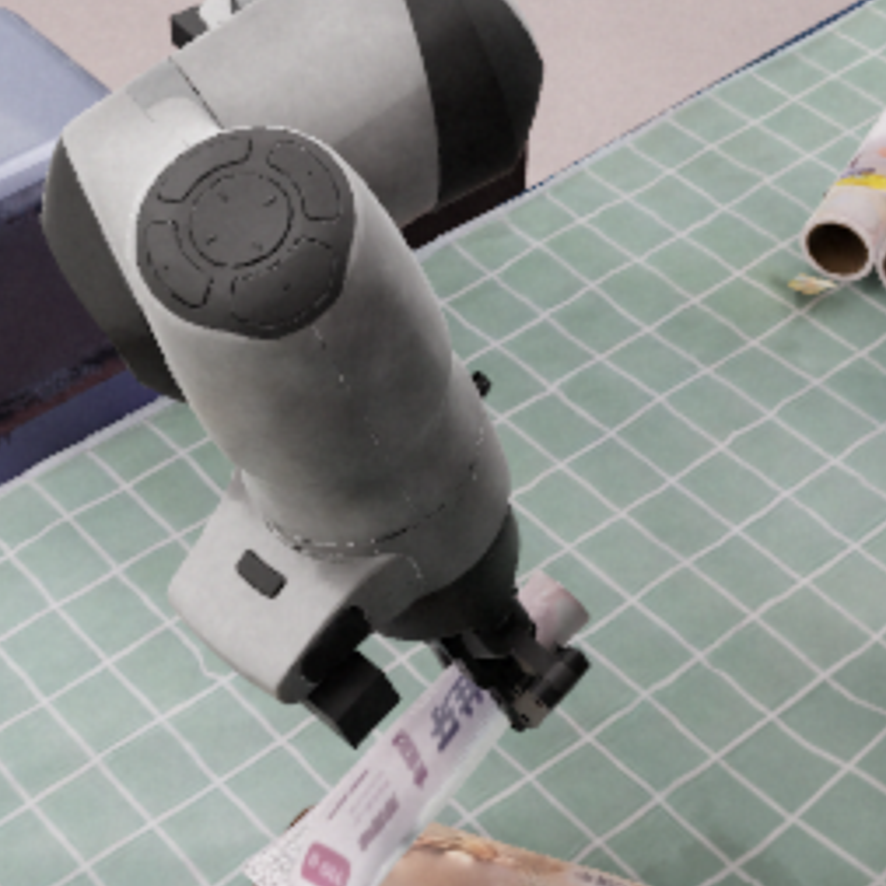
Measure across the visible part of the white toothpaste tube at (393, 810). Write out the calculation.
Physical size ≈ 4.3 cm
Edge pixels: (350, 767), (419, 836)
Size in pixels = √((419 - 350)² + (836 - 767)²) = 98 px
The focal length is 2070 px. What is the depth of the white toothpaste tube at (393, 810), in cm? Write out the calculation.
Depth = focal length × physical size / size in pixels = 2070 × 4.3 / 98 = 90.8 cm
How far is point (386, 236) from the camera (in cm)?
62.9
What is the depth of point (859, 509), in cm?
112.2
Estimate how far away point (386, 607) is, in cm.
72.5
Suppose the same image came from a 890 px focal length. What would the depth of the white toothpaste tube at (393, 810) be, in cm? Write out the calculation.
Depth = focal length × physical size / size in pixels = 890 × 4.3 / 98 = 39.1 cm
